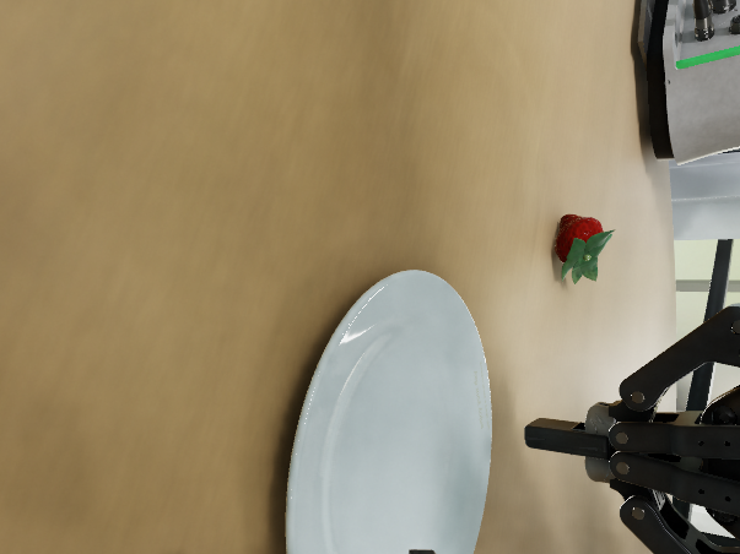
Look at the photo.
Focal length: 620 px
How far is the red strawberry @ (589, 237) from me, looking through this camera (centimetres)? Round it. It's 40 cm away.
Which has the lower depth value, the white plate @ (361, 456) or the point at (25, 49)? The point at (25, 49) is closer.
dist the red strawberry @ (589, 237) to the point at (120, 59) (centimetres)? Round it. The distance is about 33 cm.
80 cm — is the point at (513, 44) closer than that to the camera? Yes.
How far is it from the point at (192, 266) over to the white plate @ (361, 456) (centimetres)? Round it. ~10 cm
